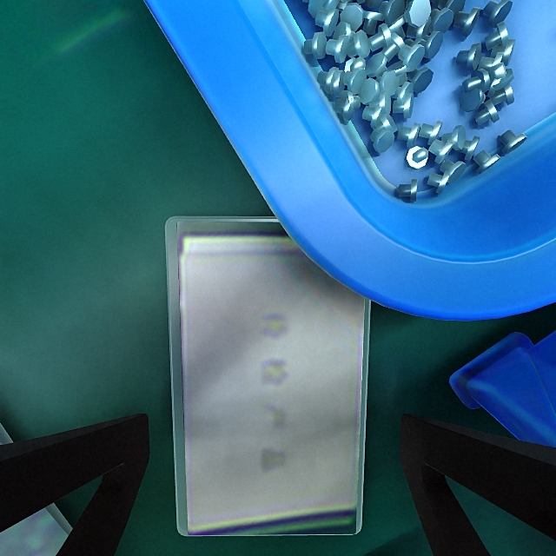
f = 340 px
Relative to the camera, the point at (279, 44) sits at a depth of 7 centimetres.
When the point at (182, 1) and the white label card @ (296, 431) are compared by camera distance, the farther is the white label card @ (296, 431).
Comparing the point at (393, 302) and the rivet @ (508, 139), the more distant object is the rivet @ (508, 139).
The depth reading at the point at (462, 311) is 7 centimetres.
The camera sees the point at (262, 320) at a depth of 10 centimetres.
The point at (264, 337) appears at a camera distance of 10 centimetres.
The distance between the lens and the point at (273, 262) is 10 centimetres.
